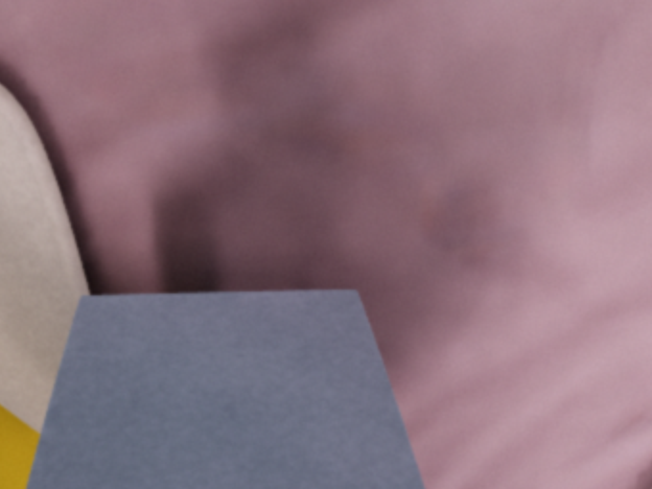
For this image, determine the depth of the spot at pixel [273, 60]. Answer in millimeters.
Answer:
162 mm.
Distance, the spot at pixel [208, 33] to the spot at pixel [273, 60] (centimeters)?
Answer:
1.8 cm.
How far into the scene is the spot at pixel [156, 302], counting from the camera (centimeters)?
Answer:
15.0 cm.
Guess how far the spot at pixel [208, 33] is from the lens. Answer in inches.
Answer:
6.2 in.
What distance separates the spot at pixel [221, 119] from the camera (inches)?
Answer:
6.6 in.
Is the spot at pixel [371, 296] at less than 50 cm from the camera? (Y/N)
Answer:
Y.
